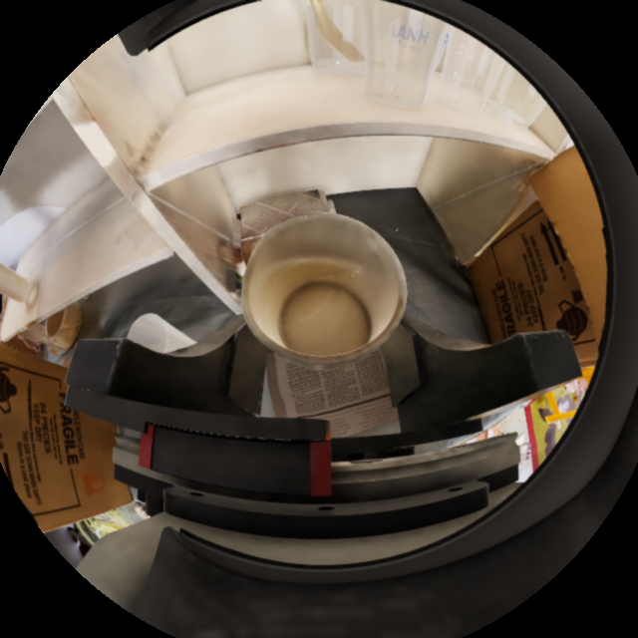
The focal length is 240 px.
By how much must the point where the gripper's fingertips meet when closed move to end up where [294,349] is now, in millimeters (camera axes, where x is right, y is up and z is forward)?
(-18, -30, 8)

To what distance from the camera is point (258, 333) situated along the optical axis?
0.309 ft

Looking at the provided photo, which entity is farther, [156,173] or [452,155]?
[452,155]

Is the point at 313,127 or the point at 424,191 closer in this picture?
the point at 313,127

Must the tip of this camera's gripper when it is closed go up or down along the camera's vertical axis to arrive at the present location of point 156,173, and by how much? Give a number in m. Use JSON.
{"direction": "up", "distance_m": 0.086}

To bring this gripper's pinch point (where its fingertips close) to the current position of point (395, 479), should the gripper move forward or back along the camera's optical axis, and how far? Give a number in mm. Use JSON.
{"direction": "back", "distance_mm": 114}

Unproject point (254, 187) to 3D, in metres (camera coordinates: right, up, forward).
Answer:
(-0.118, 0.240, 0.385)

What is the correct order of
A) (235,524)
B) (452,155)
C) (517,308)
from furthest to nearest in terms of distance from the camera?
(452,155), (517,308), (235,524)

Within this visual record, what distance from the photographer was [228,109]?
14.1 centimetres

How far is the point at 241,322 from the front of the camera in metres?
0.112

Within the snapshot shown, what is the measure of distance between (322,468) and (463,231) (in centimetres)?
44.6

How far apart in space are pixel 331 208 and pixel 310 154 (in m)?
0.123

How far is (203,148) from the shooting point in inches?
4.64

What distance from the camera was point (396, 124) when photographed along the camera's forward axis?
12.1 centimetres

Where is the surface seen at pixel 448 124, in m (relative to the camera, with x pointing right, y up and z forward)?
(0.099, 0.149, 0.123)

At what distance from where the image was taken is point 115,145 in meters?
0.081

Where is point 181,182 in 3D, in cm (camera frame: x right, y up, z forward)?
(-13.6, 13.5, 18.5)

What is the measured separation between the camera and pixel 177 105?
0.163 metres

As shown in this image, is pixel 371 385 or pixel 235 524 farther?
pixel 371 385

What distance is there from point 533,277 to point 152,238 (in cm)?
47.3

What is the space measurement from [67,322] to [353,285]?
0.590 metres

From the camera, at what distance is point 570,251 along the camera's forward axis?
146 mm

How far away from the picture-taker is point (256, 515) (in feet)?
0.075

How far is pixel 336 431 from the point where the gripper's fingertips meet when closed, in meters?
0.235

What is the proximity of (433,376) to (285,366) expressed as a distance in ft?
0.905

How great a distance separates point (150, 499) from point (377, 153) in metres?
0.494

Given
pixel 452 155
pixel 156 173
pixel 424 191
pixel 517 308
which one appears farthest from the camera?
pixel 424 191
